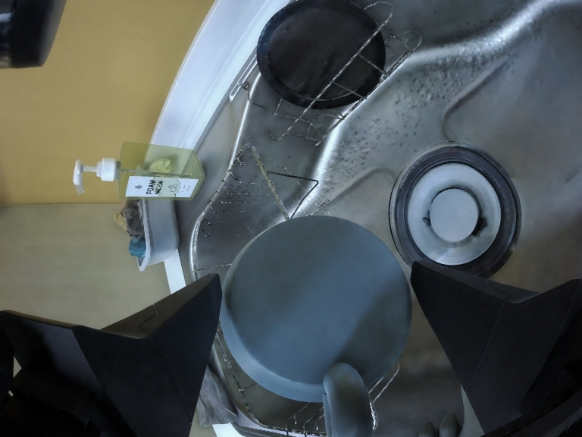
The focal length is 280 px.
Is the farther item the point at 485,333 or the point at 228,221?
the point at 228,221

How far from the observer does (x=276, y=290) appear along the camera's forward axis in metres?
0.102

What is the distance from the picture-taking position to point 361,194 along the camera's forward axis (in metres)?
0.438

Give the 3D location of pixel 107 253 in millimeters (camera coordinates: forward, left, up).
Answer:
(539, 421, -79)

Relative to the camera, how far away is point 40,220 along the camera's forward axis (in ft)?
1.500

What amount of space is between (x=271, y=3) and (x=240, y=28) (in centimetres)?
6.0

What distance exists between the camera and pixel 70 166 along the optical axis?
1.421ft

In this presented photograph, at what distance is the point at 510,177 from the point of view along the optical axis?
27.2 centimetres

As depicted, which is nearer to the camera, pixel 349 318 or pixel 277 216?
pixel 349 318

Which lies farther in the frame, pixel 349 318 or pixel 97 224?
pixel 97 224

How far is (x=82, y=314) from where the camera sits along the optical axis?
44.0cm

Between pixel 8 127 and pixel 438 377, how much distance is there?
0.752 metres

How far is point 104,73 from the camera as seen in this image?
1.026ft

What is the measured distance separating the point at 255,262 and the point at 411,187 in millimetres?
347

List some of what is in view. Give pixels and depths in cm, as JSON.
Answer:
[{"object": "wire sink rack", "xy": [264, 171], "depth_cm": 31.3}, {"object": "wire basket", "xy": [365, 44], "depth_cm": 25.5}, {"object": "blue handled disc", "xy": [319, 297], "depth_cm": 10.0}, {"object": "grey drain cover", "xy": [454, 232], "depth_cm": 33.8}, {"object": "soap dispenser bottle", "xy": [170, 179], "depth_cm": 38.5}]

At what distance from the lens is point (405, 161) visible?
1.274 feet

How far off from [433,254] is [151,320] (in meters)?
0.383

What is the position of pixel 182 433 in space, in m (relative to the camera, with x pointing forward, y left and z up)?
(0.058, 0.031, -0.061)
